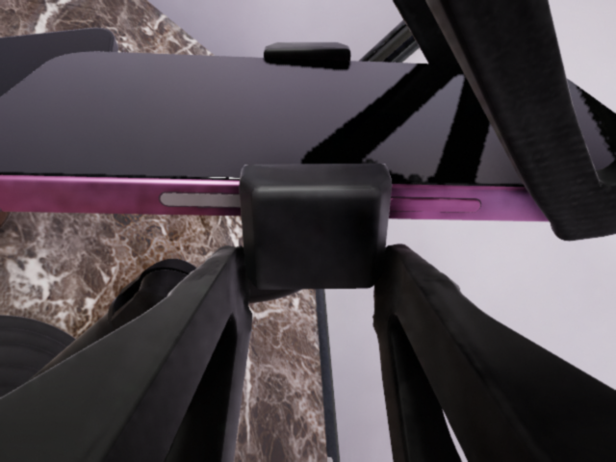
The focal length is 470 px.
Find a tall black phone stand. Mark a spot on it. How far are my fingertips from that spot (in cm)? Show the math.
Where the fingertips would meet: pixel (312, 270), depth: about 9.5 cm
Tall black phone stand: pixel (338, 231), depth: about 8.0 cm
Forward = object depth - fingertip depth = 8.0 - 9.5 = -1.5 cm
Right of the fingertips: about 0.4 cm
Down from the fingertips: about -0.8 cm
Straight-line distance = sqrt(forward^2 + right^2 + down^2) = sqrt((-1.5)^2 + 0.4^2 + (-0.8)^2) = 1.7 cm
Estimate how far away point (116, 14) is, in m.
0.48
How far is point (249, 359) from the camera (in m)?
0.36
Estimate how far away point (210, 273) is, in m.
0.07
